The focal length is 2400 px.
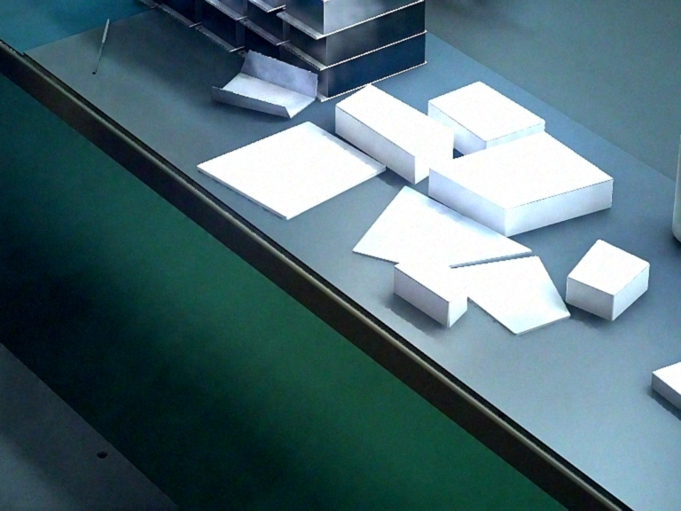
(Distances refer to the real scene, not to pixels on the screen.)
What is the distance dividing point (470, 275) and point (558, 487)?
22.3 cm

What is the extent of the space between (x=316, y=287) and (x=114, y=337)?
1.258m

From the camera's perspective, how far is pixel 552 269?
172.6 cm

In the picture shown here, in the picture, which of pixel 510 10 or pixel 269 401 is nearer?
pixel 510 10

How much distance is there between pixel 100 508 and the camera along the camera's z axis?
2101mm

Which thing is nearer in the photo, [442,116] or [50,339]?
[442,116]

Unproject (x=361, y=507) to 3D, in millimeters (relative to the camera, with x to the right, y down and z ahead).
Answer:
(23, 280, 2669)

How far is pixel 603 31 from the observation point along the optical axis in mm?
2056

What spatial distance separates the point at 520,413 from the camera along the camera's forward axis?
1582 mm

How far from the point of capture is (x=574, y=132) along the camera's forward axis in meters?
1.890

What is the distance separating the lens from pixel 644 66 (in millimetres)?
2004

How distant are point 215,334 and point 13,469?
0.820 metres

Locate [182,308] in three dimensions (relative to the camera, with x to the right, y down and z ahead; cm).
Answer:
(-19.8, 6.6, 299.6)

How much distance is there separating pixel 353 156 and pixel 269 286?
1195 mm

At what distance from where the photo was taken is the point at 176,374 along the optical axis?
287.8 cm

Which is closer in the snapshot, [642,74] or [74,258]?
[642,74]

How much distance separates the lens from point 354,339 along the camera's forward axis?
169.4 cm
